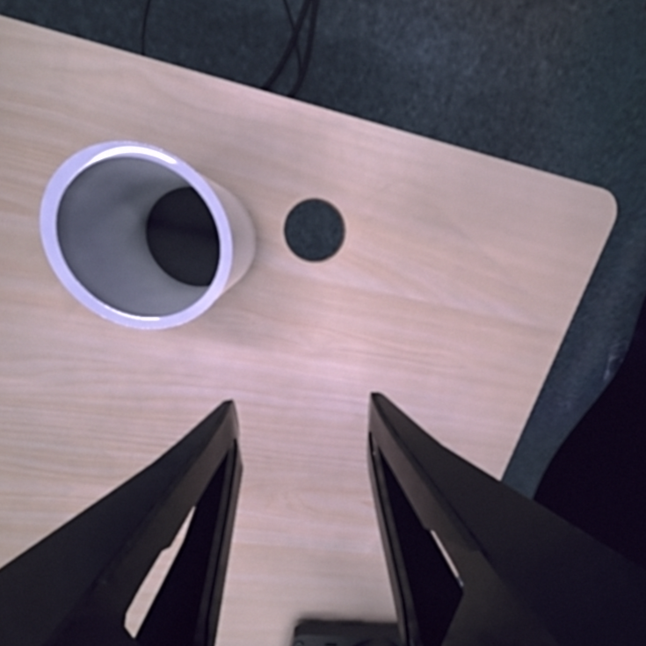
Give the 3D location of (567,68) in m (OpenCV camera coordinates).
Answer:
(0.618, -0.644, 0.758)

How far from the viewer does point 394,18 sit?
0.701 meters

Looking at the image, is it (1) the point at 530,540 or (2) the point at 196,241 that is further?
(2) the point at 196,241

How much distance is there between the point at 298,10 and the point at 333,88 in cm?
16.8

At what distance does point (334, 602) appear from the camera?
36.1 cm

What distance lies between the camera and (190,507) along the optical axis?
60mm

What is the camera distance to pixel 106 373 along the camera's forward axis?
0.851 feet

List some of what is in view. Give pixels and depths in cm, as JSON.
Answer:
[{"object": "white cup", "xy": [125, 202], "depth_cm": 18.4}]

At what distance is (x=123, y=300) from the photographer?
0.544 feet

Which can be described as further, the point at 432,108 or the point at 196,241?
the point at 432,108

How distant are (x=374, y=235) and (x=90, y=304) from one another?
0.192m

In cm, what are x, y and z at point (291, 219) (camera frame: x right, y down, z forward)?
(-8.4, -27.7, 81.0)

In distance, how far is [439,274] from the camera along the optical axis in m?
0.257

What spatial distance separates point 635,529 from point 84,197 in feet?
4.504

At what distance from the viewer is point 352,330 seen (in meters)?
0.266

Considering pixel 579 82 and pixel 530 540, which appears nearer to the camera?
pixel 530 540

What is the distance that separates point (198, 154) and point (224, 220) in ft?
0.367

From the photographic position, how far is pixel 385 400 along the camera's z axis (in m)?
0.093
